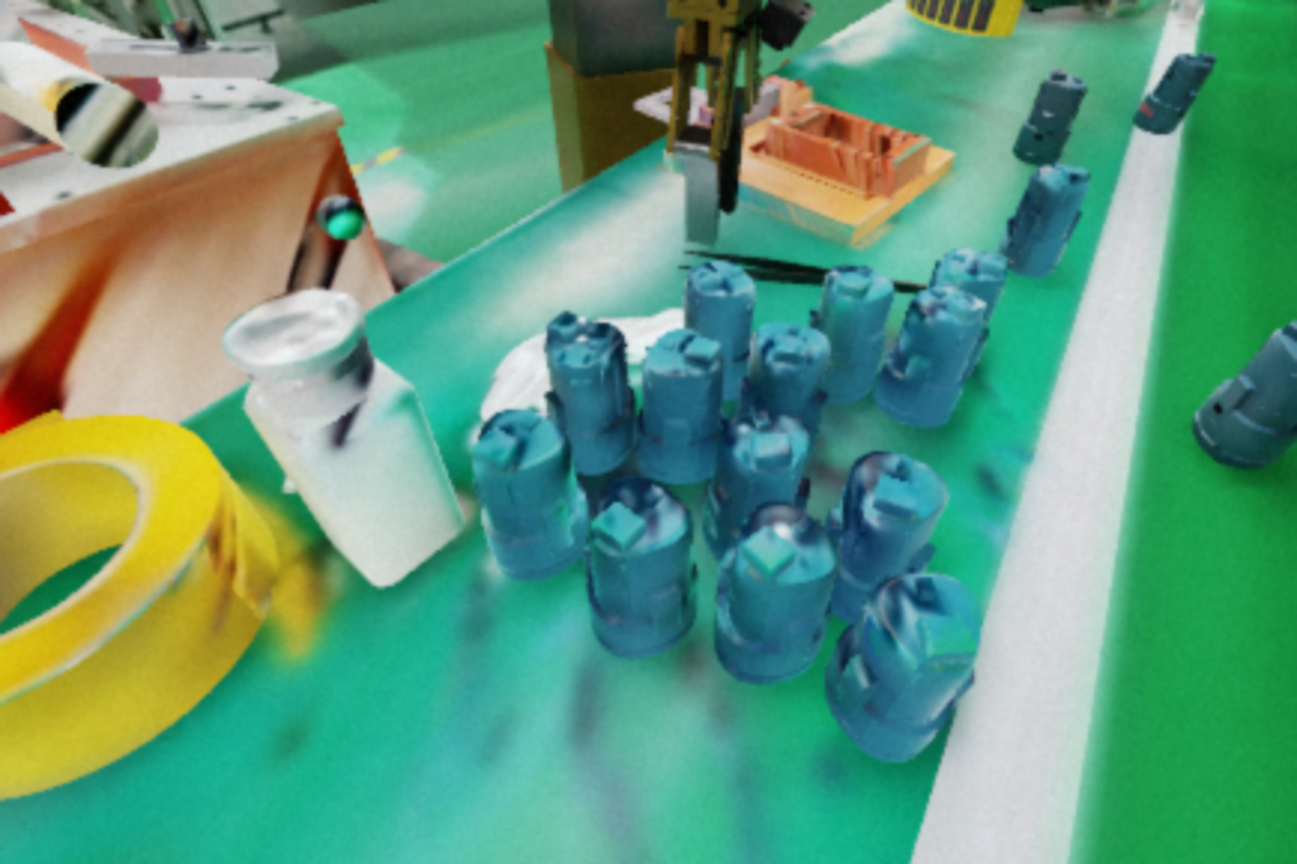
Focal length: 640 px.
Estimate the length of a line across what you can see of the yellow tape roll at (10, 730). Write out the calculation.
Physical size ≈ 13.4 cm
Edge pixels: (109, 416), (109, 762)
Size in pixels = 762 - 416 = 346 px
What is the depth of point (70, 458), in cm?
25.5
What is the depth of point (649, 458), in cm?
31.4
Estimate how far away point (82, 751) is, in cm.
21.7
